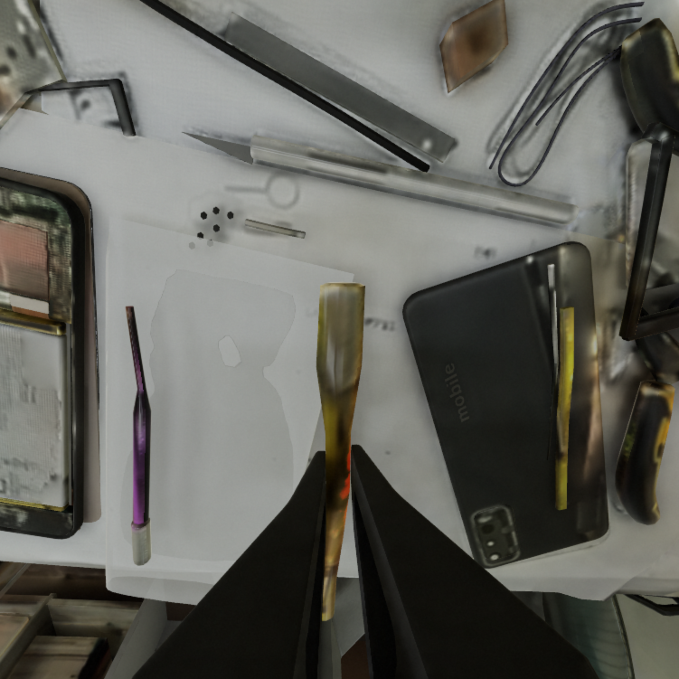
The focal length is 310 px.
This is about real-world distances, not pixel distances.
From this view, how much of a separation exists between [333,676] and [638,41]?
0.784 m

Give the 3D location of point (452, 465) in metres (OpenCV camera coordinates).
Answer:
(0.055, 0.061, 0.150)

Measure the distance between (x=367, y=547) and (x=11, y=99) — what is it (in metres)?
0.180

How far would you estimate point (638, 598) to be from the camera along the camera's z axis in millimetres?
202

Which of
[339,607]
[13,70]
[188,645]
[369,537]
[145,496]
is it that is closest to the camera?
[188,645]

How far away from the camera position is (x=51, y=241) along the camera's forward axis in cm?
10.9

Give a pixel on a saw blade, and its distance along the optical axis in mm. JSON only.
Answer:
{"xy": [356, 100], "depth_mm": 105}

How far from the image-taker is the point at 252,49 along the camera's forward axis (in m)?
0.099

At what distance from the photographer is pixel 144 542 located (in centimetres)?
14.0

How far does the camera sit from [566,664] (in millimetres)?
35

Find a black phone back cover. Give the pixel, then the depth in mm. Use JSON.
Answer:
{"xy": [492, 369], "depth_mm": 135}

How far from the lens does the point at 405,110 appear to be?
10.6cm

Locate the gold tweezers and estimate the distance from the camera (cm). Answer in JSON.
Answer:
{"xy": [342, 358], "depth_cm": 8.9}

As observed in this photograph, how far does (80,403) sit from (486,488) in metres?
0.194

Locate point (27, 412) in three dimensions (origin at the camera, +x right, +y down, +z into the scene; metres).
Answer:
(-0.131, 0.031, 0.128)

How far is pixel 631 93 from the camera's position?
0.340 feet

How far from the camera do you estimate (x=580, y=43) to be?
10.1 cm

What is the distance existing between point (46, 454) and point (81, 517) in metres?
0.042

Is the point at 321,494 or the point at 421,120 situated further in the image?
the point at 421,120

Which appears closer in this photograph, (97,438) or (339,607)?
(97,438)
